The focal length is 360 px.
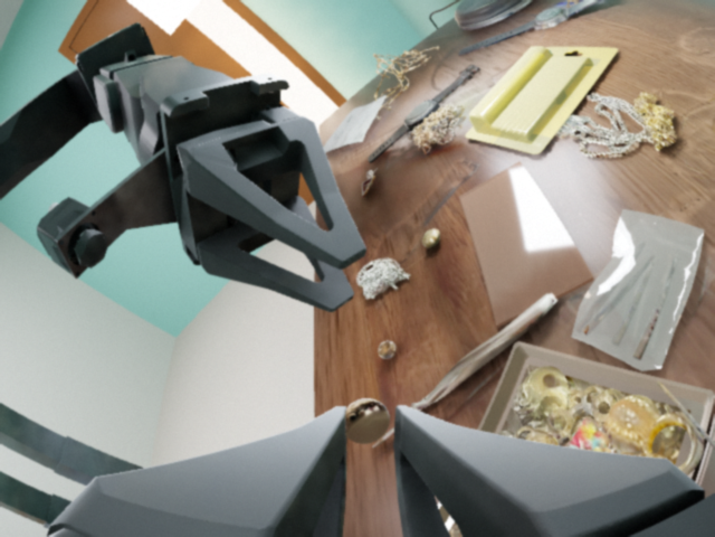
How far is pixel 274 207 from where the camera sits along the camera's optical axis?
13.8cm

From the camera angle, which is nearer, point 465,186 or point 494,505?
point 494,505

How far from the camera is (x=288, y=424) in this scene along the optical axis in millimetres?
1416

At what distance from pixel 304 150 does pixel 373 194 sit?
189mm

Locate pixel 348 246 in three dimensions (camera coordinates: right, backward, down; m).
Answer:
(-0.004, -0.139, -0.008)

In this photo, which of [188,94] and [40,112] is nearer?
[188,94]

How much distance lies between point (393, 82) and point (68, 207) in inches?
18.99

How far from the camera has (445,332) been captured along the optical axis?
0.198 m

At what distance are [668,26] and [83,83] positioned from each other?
0.648 m

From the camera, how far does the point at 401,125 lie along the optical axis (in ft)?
1.238

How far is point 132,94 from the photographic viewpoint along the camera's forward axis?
18.0 centimetres

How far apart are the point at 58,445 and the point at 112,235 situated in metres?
0.449

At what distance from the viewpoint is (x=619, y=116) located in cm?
17.6

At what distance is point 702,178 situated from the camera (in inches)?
4.82

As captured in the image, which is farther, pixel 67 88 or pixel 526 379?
pixel 67 88

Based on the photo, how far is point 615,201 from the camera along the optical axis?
0.159 m

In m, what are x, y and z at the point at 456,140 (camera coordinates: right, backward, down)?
(0.086, -0.296, -0.112)
